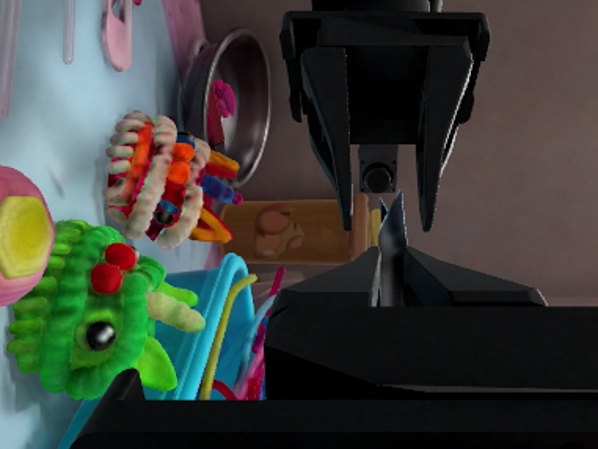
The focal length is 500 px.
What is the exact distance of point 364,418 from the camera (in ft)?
0.234

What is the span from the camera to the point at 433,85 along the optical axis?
21.2 centimetres

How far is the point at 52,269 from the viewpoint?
0.851 ft

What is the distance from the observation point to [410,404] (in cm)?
7.3

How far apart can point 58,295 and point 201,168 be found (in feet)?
0.445

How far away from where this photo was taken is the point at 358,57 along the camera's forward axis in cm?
22.8

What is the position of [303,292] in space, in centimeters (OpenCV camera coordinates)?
(0.1, 1.3, 9.8)

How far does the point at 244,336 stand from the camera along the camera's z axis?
0.454 m

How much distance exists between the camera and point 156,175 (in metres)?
0.328

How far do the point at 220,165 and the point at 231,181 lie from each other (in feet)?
0.306

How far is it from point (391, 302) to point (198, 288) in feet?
0.714

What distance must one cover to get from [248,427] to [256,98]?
48.5 cm

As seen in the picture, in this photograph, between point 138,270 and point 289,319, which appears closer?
point 289,319

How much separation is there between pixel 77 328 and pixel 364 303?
0.649 ft

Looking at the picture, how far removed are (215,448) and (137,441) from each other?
0.011 metres

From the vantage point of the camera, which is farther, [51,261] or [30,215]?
[51,261]

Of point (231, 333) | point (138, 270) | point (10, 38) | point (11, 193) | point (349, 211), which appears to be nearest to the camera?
point (11, 193)

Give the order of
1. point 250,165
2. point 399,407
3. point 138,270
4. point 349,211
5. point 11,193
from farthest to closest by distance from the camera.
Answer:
point 250,165 → point 138,270 → point 349,211 → point 11,193 → point 399,407

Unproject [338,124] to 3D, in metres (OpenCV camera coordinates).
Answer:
(0.017, -0.043, 0.214)

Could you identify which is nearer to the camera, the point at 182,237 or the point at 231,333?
the point at 182,237

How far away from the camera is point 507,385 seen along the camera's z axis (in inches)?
2.98

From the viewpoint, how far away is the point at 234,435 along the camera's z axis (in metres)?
0.072

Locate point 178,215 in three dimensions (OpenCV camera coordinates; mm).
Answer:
(-81, -6, 356)
